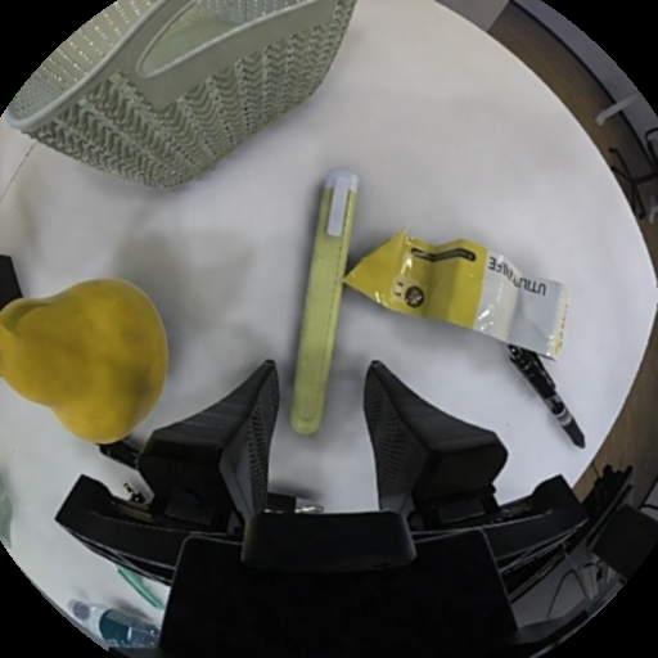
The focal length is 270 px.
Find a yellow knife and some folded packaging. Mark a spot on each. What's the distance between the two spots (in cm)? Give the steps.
Yellow knife: at (310, 342), depth ≈ 11.6 cm
Folded packaging: at (453, 271), depth ≈ 10.7 cm
Gap in the image plane ≈ 6.9 cm
Depth gap = 11.6 - 10.7 = 0.9 cm
Straight-line distance = √(gap in the image plane² + depth gap²) = √(6.9² + 0.9²) = 7.0 cm
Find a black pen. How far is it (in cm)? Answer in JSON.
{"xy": [548, 391], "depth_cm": 12.4}
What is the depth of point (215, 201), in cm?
11.8
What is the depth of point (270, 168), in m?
0.119
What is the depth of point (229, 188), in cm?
11.8
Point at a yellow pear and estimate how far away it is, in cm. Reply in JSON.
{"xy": [108, 386], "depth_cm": 7.0}
